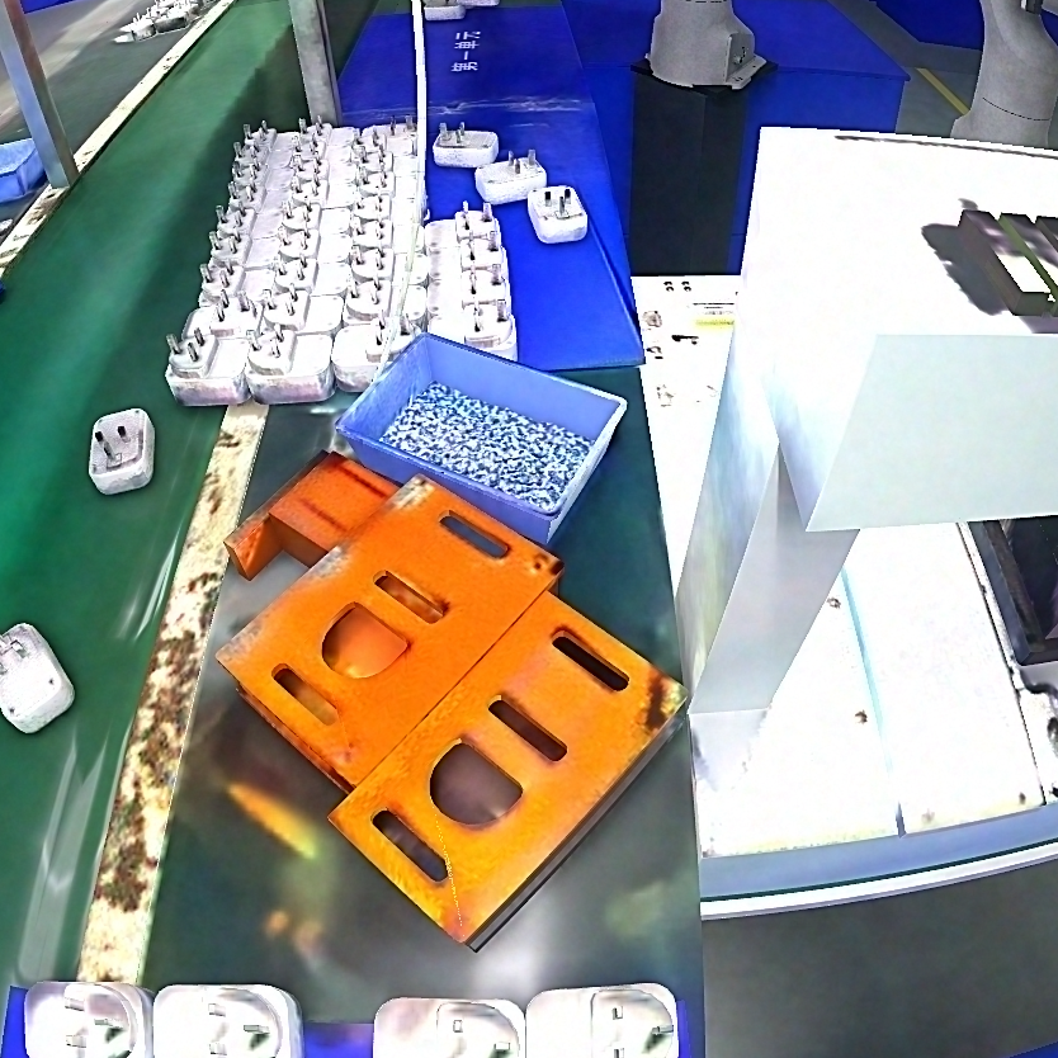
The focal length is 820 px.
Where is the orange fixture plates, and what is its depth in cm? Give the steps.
Location: (396, 655)
Endpoints: (276, 730), (497, 521)
Size in the image = sqrt((497 - 276)^2 + (730 - 521)^2) = 304 px
Physical size ≈ 19.9 cm
Distance from the camera = focal length * physical size / size in the image = 820 * 19.9 / 304 = 53.7 cm
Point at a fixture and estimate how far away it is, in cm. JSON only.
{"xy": [472, 784], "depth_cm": 47.1}
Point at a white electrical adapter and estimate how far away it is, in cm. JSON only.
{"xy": [553, 223], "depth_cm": 85.2}
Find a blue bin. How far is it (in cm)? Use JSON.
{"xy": [483, 369], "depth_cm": 68.9}
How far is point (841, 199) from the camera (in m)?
0.27
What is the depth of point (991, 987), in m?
0.83
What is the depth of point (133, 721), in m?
0.54
